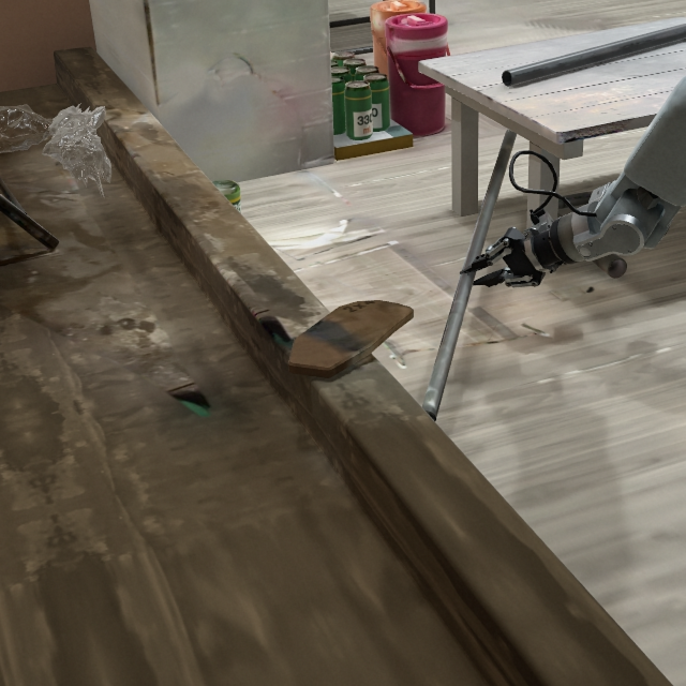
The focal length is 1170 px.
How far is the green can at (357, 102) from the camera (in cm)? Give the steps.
Actual span ≈ 12.6 cm
Endpoints: (357, 80), (359, 140)
Span in pixels = √((359 - 357)² + (140 - 80)²) = 60 px
Depth = focal length × actual span / span in pixels = 1170 × 12.6 / 60 = 245.7 cm
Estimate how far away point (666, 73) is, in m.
1.976
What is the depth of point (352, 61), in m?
2.644
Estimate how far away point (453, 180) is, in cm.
219.0
